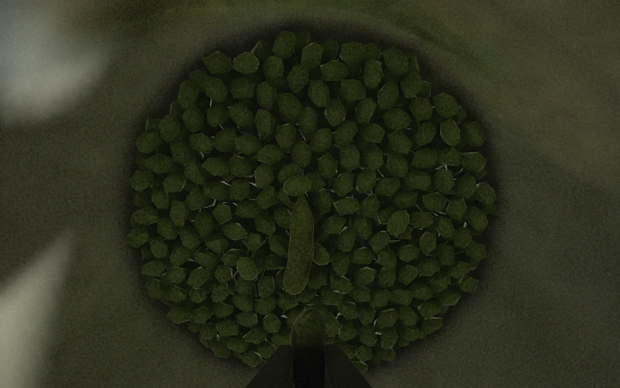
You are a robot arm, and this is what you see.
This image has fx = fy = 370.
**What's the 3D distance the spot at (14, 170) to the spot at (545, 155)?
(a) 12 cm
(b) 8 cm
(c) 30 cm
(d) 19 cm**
d

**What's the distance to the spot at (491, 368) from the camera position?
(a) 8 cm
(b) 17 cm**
b

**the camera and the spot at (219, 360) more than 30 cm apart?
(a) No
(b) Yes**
a

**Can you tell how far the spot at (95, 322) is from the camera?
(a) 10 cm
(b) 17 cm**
b

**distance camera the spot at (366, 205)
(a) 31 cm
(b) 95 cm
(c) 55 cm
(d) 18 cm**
d

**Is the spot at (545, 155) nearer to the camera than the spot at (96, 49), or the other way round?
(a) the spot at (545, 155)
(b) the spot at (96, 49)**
b

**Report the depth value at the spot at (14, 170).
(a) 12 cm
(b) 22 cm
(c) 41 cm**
a

